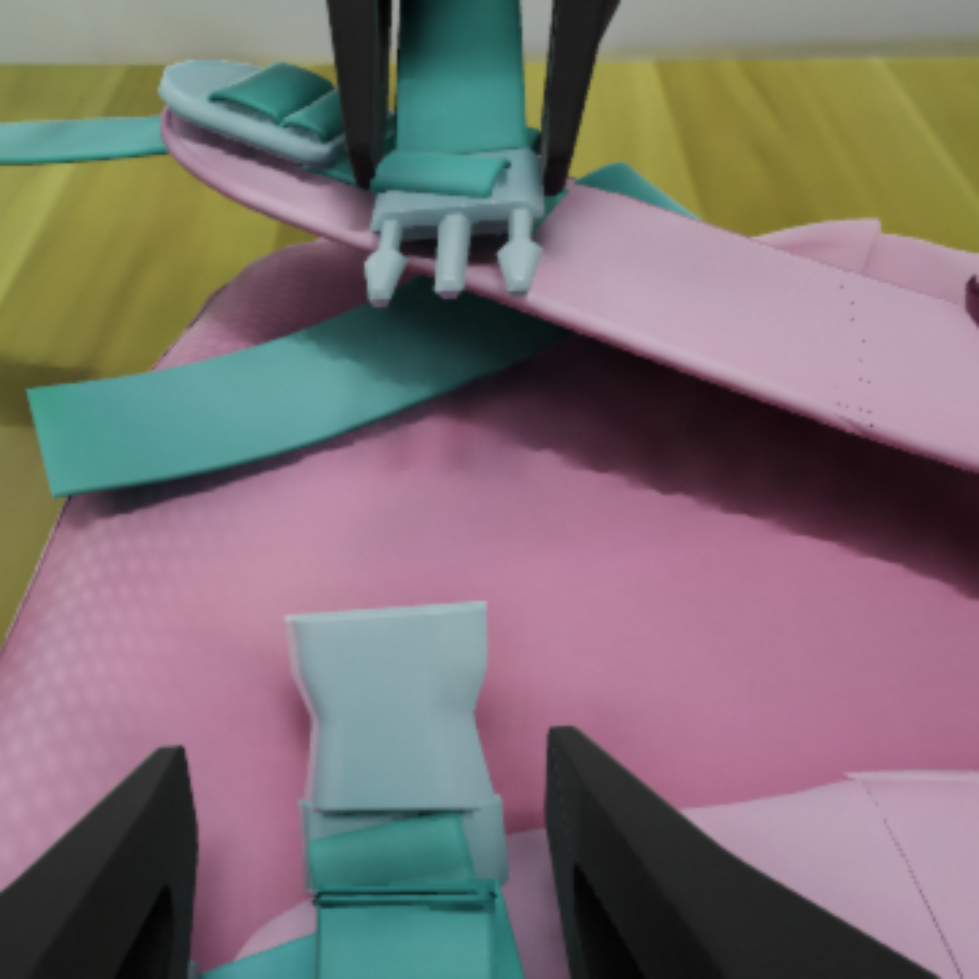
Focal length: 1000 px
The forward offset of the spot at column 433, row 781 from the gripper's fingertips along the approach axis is 0.5cm.
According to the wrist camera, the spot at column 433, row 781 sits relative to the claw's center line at 0.5cm down.
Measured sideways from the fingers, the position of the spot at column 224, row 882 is 1.8cm to the left.
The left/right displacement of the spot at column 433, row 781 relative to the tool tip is 0.8cm to the right.
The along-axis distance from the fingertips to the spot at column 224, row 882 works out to 0.6cm.
